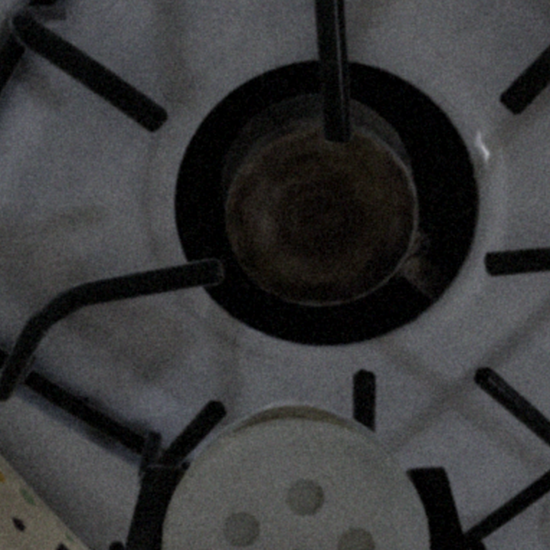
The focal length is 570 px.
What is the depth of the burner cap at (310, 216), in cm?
17.4
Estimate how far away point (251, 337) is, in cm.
21.0
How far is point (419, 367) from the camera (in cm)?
22.0
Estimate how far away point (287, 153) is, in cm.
15.7
